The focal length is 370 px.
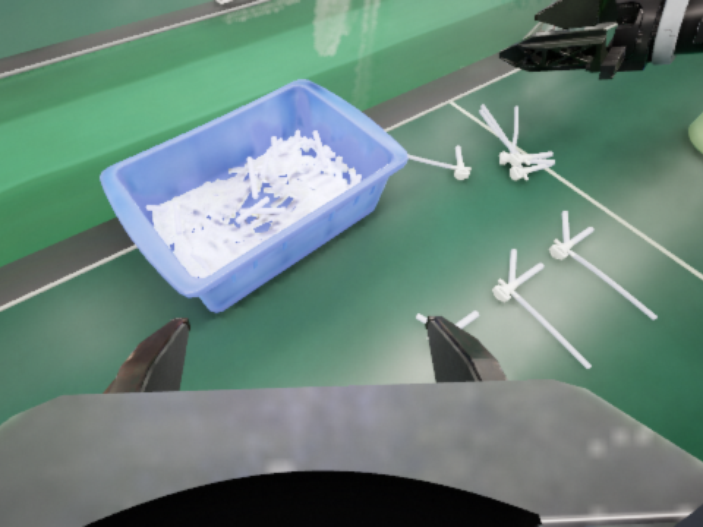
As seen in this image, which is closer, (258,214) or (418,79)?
(258,214)

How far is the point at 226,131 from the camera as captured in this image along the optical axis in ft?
1.01

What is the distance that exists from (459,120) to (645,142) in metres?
0.19

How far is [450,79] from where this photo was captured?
0.47 metres

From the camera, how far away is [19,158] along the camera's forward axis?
1.109 feet

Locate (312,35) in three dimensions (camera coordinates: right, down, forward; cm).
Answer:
(-5.8, -31.7, 50.8)

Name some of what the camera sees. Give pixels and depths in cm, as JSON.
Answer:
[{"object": "blue plastic bin", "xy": [302, 106], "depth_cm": 34.7}]

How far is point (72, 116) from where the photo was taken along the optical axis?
1.242ft

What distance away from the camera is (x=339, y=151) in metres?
0.34

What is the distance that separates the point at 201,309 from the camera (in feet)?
0.89

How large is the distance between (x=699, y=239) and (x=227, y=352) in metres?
0.41

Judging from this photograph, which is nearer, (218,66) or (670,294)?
(670,294)

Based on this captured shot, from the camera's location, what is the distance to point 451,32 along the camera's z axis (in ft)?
1.76

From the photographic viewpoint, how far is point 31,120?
0.37 m

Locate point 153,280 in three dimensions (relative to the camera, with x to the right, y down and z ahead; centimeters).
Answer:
(-16.2, 1.4, 27.9)

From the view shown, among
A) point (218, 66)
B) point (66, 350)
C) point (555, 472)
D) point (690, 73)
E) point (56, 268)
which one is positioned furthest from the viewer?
point (690, 73)

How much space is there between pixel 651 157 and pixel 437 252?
0.27m
